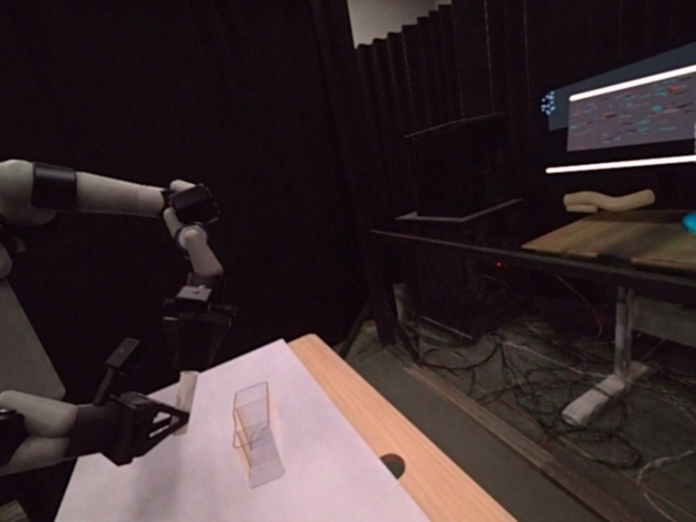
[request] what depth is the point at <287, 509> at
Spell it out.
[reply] four hundred seventy-three millimetres
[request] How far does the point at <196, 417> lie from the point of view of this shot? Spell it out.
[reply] seven hundred twenty-one millimetres
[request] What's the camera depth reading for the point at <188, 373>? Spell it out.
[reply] four hundred ninety millimetres
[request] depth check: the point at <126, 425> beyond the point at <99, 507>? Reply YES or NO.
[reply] NO
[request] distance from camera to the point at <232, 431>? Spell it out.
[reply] six hundred fifty-four millimetres
